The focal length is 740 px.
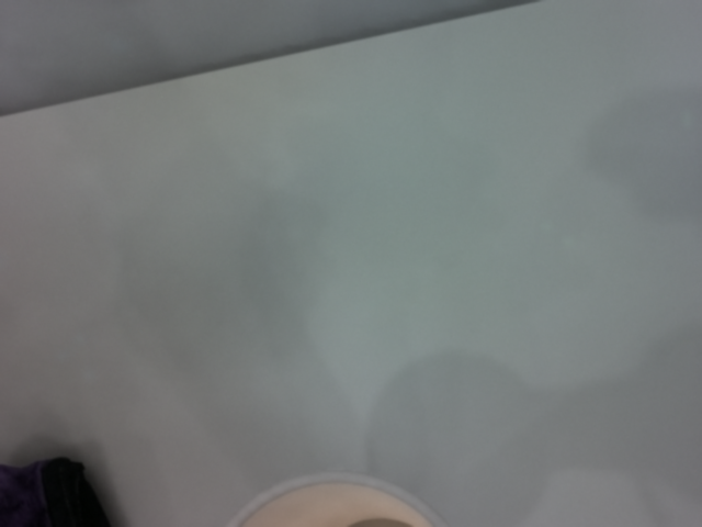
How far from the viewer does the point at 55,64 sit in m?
0.402

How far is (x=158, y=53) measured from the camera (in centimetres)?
40.1

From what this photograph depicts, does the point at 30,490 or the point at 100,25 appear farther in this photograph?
the point at 100,25

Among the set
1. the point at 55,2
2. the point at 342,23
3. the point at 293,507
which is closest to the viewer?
the point at 293,507

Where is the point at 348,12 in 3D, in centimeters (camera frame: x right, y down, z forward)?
(-0.1, -13.0, 38.5)

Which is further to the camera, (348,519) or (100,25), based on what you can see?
(100,25)

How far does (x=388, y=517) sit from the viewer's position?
0.241 m

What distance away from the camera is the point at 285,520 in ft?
0.660

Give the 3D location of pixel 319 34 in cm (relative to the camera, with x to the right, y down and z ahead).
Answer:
(-1.7, -12.3, 39.9)

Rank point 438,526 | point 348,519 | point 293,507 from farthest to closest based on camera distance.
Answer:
point 348,519 → point 293,507 → point 438,526

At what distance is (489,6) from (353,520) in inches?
10.83

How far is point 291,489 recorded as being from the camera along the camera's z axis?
0.180 metres

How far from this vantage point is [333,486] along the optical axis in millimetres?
185

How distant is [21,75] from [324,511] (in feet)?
1.030

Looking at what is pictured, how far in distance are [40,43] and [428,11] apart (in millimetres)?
203

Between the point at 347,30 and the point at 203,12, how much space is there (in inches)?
3.00

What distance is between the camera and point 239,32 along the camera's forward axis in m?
0.392

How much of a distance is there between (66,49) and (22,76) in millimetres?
37

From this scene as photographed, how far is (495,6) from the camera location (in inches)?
15.40

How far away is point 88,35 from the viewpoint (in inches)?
15.08

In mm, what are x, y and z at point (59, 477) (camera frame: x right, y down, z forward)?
(-119, 87, 303)
